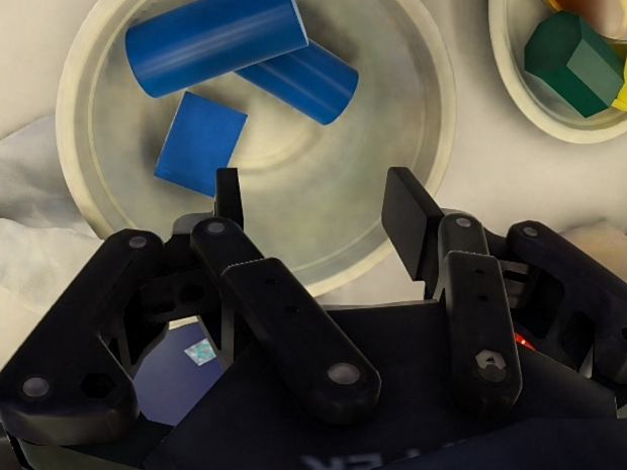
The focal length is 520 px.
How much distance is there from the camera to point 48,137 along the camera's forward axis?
224mm

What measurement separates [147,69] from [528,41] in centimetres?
19.2

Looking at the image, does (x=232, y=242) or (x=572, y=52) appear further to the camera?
(x=572, y=52)

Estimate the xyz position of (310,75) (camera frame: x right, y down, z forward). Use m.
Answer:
(0.000, -0.064, 0.202)

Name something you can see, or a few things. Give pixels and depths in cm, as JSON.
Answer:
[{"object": "long blue block", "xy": [234, 21], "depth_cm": 15.8}, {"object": "dark green block", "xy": [568, 43], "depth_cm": 21.4}, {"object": "small blue block", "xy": [198, 138], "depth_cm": 21.9}]

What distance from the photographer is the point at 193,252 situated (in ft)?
0.40

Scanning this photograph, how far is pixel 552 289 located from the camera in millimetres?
131

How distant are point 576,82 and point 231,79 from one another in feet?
0.54

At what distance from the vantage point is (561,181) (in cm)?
29.4

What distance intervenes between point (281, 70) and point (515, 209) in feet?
0.57

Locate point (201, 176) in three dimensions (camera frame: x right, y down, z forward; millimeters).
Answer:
(-50, -26, 226)

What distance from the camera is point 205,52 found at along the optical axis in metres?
0.16

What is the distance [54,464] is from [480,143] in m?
0.25

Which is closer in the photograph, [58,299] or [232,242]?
[58,299]

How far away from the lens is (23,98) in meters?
0.22

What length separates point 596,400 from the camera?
0.273 ft

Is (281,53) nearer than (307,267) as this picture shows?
Yes

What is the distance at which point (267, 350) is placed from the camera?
8.7cm
